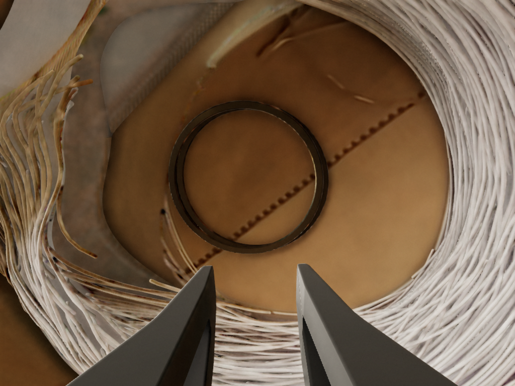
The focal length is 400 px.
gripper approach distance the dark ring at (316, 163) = 121 mm.
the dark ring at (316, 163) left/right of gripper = Right.
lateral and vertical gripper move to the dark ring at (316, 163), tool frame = Right: 36 mm / down: 19 mm.
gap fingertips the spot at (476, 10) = 131 mm.
